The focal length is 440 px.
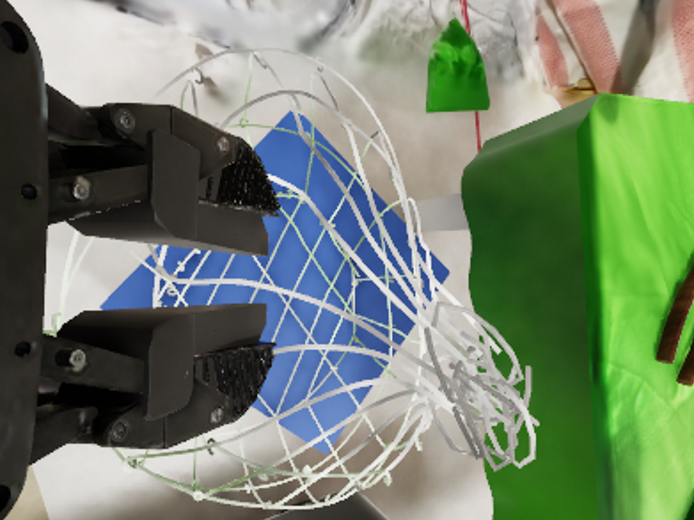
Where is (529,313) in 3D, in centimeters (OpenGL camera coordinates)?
(14.9, -4.3, -33.4)

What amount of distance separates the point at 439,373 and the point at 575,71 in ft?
3.64

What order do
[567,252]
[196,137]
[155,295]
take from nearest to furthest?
[196,137] → [155,295] → [567,252]

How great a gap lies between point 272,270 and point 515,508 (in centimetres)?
32.4

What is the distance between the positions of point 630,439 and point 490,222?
8.07 inches

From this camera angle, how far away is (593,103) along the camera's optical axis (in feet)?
0.95

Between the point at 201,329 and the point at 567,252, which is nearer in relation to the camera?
the point at 201,329

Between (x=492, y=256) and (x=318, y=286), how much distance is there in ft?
0.62

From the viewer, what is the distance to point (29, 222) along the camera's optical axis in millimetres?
76

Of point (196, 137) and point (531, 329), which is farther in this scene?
point (531, 329)

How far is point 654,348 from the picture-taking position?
316 mm

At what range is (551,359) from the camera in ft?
1.04

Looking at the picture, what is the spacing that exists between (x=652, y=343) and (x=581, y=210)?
0.437 ft

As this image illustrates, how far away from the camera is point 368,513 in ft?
2.00

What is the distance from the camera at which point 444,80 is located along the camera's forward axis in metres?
0.86

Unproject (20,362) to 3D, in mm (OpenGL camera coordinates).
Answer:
(-48, -16, -74)

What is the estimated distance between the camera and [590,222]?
0.940 ft

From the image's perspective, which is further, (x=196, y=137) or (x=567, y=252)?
(x=567, y=252)

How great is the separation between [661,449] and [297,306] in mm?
356

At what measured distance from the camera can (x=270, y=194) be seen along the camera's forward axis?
7.32 inches

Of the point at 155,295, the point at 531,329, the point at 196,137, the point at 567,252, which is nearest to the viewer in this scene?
the point at 196,137

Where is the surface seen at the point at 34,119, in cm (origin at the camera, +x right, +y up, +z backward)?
(-4.6, 2.1, -7.7)

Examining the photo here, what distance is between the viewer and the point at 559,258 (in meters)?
0.30
